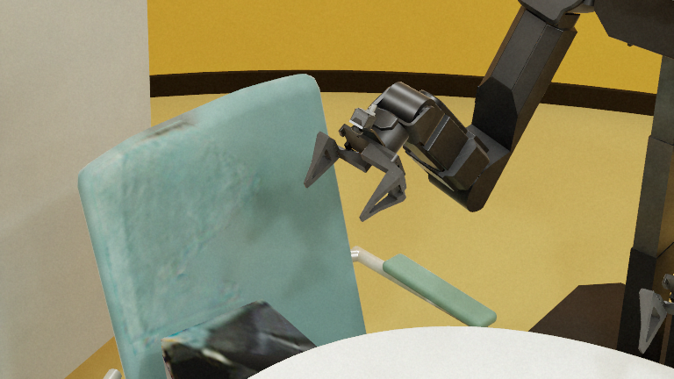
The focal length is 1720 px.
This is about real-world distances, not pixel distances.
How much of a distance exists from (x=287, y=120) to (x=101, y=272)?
1.361 ft

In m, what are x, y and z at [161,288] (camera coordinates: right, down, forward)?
(-0.275, 0.155, 2.711)

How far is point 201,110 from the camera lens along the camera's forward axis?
2734 millimetres

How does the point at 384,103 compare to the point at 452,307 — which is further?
the point at 452,307

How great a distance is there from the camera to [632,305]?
2989 millimetres

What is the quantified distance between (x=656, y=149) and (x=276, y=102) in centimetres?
62.6

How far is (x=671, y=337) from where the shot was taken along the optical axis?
2.965 meters

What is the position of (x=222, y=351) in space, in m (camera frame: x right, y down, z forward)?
(-0.173, 0.245, 2.603)

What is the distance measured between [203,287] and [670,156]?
0.787 metres

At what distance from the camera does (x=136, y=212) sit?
2.652 metres

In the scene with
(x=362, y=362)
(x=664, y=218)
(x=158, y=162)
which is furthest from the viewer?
(x=664, y=218)

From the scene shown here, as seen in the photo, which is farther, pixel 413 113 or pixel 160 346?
pixel 160 346

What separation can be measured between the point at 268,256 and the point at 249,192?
0.393 feet

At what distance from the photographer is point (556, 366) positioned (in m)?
2.465

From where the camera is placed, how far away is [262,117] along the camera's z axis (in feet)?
9.166

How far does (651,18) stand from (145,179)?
31.69 inches

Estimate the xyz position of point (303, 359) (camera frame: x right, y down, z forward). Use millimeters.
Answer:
(-48, 243, 2467)

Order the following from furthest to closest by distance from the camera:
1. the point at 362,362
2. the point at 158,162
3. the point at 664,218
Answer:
the point at 664,218 > the point at 158,162 > the point at 362,362

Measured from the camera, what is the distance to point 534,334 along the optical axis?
2.525 meters

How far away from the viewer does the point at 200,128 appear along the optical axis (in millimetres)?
2718

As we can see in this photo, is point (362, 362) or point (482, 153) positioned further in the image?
point (482, 153)

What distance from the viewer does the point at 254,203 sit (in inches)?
110.79

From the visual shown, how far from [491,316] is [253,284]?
0.393 meters
